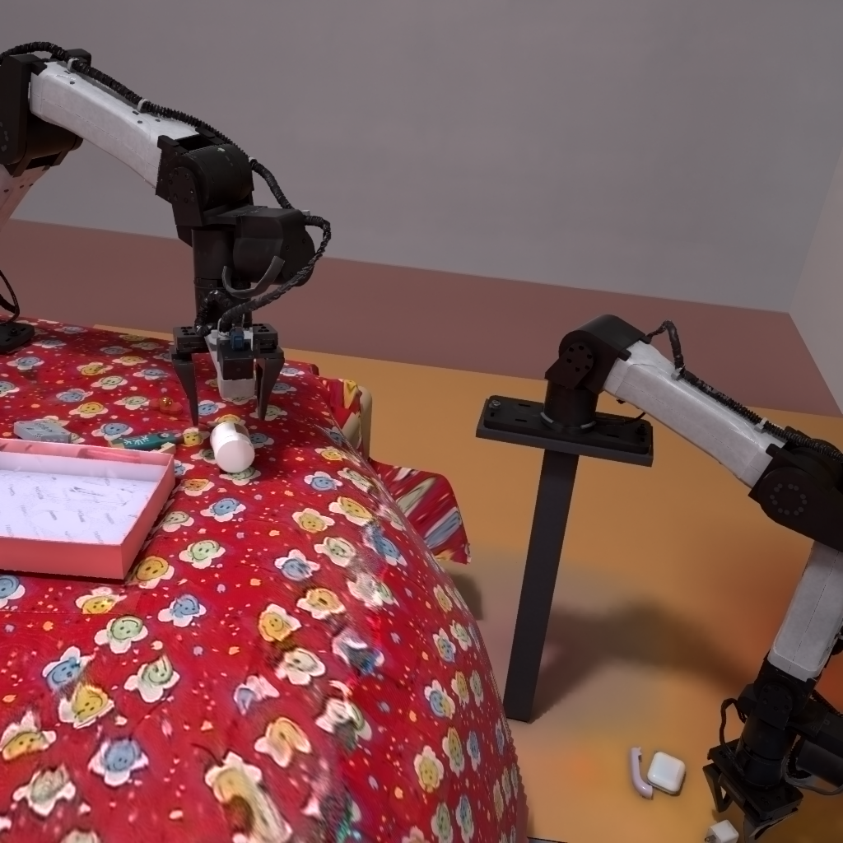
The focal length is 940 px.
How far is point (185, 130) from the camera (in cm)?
93.2
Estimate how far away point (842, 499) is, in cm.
93.3
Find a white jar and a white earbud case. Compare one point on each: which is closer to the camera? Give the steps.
White jar: pixel (235, 454), depth: about 99.3 cm
White earbud case: pixel (673, 772), depth: about 128.3 cm
Compare the depths: 99.3 < 128.3
Closer to the camera: white jar
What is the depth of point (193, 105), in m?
2.55
